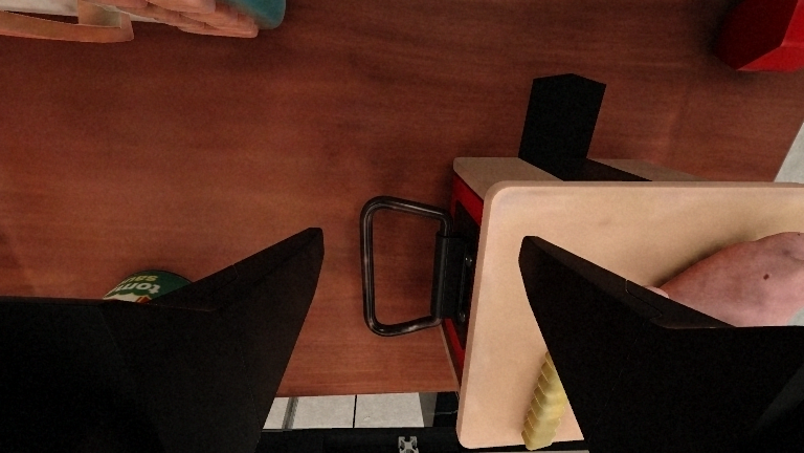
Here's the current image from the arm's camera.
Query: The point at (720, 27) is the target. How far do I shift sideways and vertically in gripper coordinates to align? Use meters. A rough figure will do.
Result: right by 0.19, up by 0.07
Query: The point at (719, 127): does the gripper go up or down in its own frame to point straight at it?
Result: up
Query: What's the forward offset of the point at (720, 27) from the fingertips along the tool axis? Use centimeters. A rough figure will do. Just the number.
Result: 16
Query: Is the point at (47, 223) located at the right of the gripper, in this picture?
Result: no
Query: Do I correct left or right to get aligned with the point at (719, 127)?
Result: right
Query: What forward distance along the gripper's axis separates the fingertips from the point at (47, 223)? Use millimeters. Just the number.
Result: 99
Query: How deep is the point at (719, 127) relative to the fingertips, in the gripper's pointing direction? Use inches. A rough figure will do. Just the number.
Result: 6
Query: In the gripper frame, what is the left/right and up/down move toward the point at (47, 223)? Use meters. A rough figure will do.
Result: left by 0.24, down by 0.04
